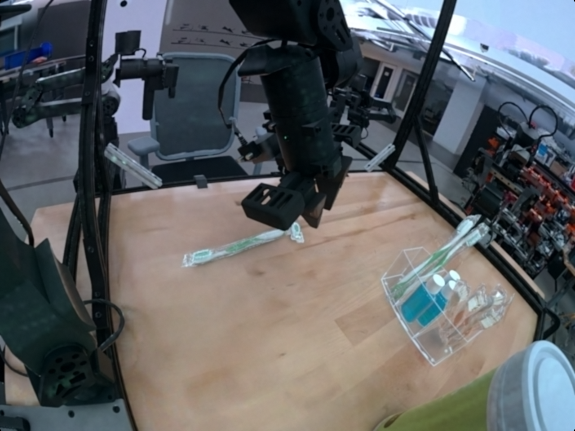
range to the spot at pixel (152, 65) = 0.47 m
the spot at pixel (185, 390) depth estimate = 0.20 m
the clear plastic divided holder at (410, 287) range from camera = 0.33 m
measured distance the green toothbrush at (215, 254) to the orange toothbrush at (456, 303) = 0.32 m
the spot at pixel (438, 245) distance from the clear plastic divided holder at (410, 287) = 0.29 m
